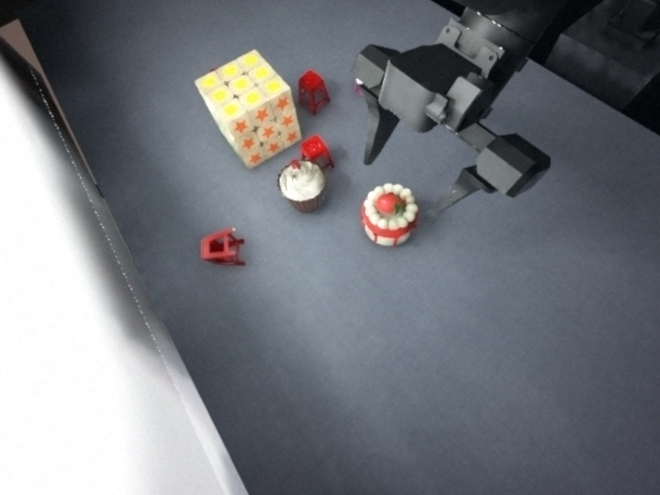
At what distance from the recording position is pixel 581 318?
1.144 ft

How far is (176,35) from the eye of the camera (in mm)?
595

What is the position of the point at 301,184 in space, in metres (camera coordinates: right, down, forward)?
(-0.032, -0.071, 0.381)

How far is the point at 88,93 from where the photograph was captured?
1.822 feet

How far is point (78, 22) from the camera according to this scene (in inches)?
25.06

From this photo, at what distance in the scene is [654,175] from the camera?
40.6cm

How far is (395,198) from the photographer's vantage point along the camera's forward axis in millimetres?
352

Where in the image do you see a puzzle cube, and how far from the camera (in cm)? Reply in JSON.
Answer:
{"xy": [260, 131], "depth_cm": 42.2}

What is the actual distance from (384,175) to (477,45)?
0.687ft

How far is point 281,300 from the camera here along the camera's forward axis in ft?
1.264

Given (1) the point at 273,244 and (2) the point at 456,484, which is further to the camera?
(1) the point at 273,244

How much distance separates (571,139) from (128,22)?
2.471ft

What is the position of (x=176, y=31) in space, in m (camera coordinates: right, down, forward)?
(-0.267, -0.377, 0.599)

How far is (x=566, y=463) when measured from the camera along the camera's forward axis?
30.1 cm

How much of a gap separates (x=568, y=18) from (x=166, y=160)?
1.982m

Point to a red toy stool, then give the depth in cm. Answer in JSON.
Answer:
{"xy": [209, 250], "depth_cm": 38.6}

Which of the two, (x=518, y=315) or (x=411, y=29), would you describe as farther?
(x=411, y=29)

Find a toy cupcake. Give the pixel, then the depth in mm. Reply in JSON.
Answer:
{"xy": [308, 188], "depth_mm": 380}

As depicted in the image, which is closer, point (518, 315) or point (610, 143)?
point (518, 315)

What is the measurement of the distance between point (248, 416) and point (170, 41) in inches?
24.10
